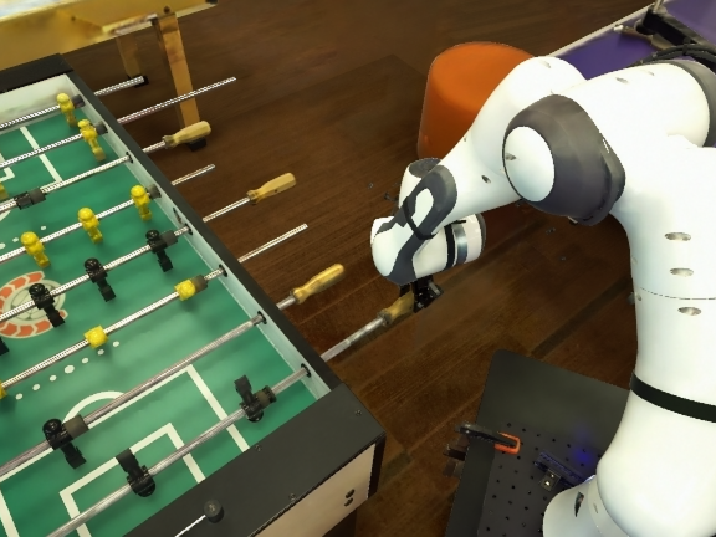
How far would I have to move to get from the foosball rod at [128, 460] to the surface at [15, 464] in a straight line (meters)?
=> 0.20 meters
I want to know how far the surface at [653, 389] is from the surface at [67, 160]. (Unit: meters)
=> 1.49 meters
How much farther away does the surface at [67, 160] sit than the foosball rod at [128, 460] (meters)?
=> 0.63 meters
Could you estimate how far the surface at [15, 464] is from the camera (meters)?
=> 0.92 meters
How do the surface at [653, 389] and the surface at [573, 302] compare, which is closer to the camera?
=> The surface at [653, 389]
Tell me if the surface at [315, 394] is nearer to the camera than 3 meters. Yes or no?
=> Yes
Please report the distance between the lens and the surface at [471, 413]. (Unit: meters)
=> 1.88 meters
What's the depth to the surface at [312, 332] (meters)?
=> 2.06 meters
